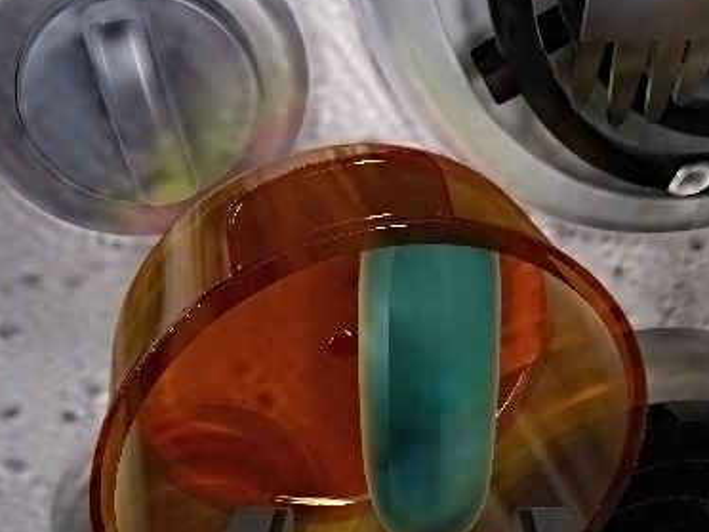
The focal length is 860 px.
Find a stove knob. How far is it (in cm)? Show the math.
Position in the image: (122, 98)
Endpoints: (17, 89), (260, 89)
Span in the image = 260 - 17 = 243 px
Physical span ≈ 3.5 cm
Distance from the camera = focal length · physical span / span in the image = 860 · 3.5 / 243 = 12.4 cm
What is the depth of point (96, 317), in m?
0.16
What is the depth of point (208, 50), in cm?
13.1
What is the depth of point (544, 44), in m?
0.14
